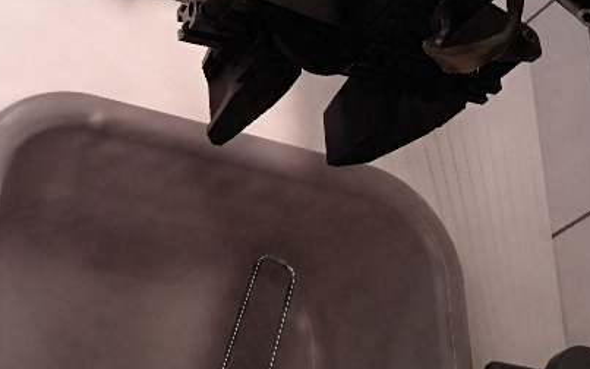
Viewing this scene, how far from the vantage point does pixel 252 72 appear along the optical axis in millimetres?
346

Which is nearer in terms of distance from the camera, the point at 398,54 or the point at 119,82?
the point at 398,54

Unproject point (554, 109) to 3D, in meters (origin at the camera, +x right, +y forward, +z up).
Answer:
(0.101, 0.516, 0.030)

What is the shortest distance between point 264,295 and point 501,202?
95 millimetres

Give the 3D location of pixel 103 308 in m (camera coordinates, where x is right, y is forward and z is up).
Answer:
(-0.067, 0.453, -0.043)

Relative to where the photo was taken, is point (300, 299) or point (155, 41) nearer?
point (155, 41)

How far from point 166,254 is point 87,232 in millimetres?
31

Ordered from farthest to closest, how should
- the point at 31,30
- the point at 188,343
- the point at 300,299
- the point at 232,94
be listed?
the point at 300,299
the point at 188,343
the point at 31,30
the point at 232,94

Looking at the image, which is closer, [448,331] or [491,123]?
[448,331]

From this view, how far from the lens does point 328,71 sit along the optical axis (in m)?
0.34

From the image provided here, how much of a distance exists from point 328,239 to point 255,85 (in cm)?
13.9

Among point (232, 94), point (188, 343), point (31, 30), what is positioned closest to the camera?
point (232, 94)

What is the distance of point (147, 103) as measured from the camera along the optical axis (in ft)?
1.42

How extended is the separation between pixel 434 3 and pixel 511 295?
17.6 cm

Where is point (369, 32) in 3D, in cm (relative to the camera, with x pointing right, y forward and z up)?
(1.9, 33.9, 3.9)

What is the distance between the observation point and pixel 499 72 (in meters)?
0.38

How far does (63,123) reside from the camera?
40.8 centimetres

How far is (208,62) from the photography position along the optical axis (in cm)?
38.3

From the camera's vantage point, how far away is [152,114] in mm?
423

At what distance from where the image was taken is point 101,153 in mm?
425

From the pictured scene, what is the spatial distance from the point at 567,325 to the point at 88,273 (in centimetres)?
17.4

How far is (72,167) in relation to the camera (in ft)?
1.41

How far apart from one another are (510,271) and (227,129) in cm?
15.3
